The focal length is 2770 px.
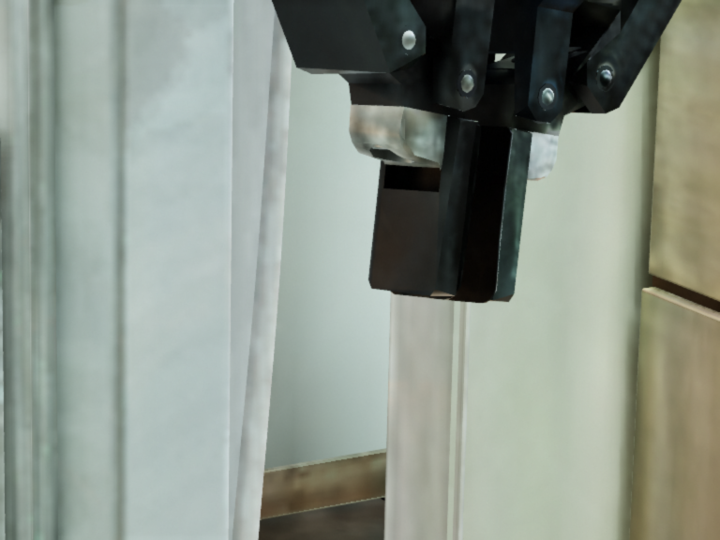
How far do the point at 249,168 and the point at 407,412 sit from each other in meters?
1.137

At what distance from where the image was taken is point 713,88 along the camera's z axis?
1.718 meters

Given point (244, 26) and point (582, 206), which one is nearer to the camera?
point (244, 26)

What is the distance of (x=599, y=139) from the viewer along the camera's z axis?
1784 millimetres

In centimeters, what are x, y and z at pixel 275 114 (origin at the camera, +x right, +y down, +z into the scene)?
(-2.1, -3.9, 69.4)

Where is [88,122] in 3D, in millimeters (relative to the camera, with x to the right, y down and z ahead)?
(-62, -34, 635)

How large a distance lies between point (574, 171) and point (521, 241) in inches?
2.26

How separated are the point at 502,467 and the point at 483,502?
1.03 inches

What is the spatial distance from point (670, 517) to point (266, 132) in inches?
45.10

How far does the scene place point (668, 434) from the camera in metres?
1.791

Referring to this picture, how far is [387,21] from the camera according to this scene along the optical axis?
54.9 cm

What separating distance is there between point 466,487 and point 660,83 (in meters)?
0.289

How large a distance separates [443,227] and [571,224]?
1.227 metres

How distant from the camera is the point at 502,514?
1814mm

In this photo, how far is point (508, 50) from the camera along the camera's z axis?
0.584m

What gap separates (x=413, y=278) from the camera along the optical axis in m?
0.572

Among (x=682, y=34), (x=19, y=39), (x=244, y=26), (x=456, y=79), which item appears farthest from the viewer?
(x=682, y=34)

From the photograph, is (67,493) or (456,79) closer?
(456,79)

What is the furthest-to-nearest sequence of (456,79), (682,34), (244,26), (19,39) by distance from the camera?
1. (682,34)
2. (244,26)
3. (19,39)
4. (456,79)

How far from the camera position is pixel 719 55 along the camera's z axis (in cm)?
170.9

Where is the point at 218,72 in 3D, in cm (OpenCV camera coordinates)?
(-3.3, -4.6, 64.9)

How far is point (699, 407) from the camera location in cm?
175.9
